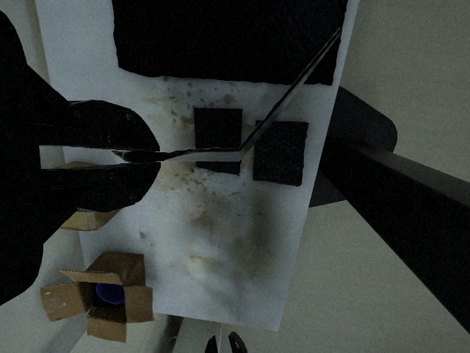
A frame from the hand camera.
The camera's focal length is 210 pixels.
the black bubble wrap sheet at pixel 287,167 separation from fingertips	32.5 centimetres
